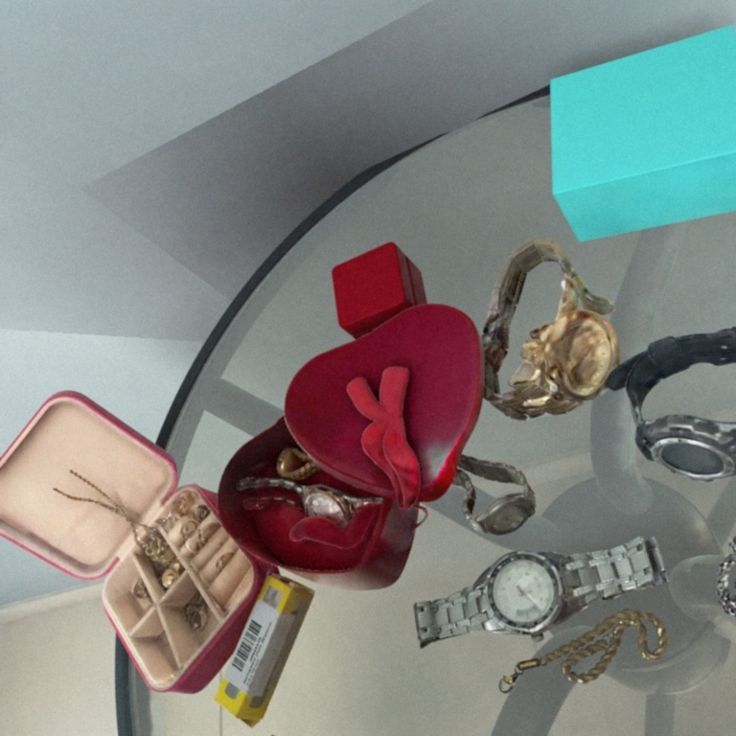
Is the black watch at (x=679, y=438) at a shallower depth than the yellow carton at (x=284, y=605)? (Y/N)
Answer: Y
Tell me if the spot at (x=407, y=521) is beyond 20 cm from the camera. (Y/N)
Answer: Y
Which object has the greater depth, the pink jewelry box at (x=80, y=473) or the large gold watch at (x=554, y=361)?
Answer: the pink jewelry box
